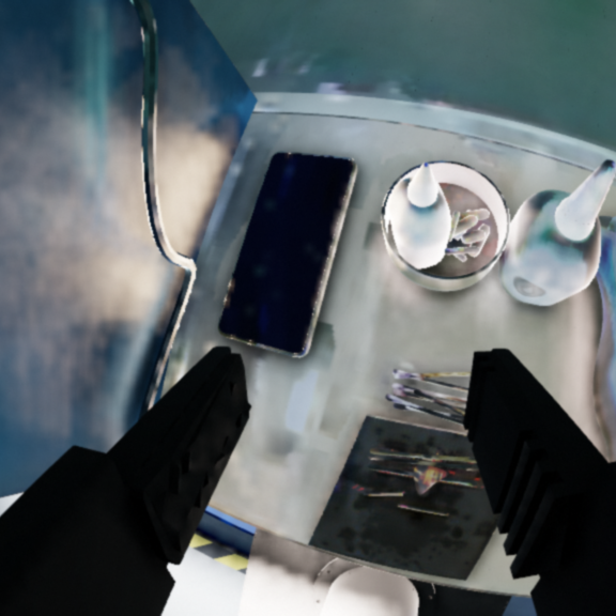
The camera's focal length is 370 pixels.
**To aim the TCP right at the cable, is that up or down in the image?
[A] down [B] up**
B

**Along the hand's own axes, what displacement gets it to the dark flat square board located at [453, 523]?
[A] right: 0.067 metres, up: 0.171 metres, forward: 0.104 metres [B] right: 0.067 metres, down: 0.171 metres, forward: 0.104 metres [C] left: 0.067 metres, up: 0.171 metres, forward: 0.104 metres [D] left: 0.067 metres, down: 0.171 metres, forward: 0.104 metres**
B

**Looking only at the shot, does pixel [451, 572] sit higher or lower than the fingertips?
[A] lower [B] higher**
A

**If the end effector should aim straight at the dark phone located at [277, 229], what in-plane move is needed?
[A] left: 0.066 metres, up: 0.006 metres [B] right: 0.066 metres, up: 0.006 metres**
A

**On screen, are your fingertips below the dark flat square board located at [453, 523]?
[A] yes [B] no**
B

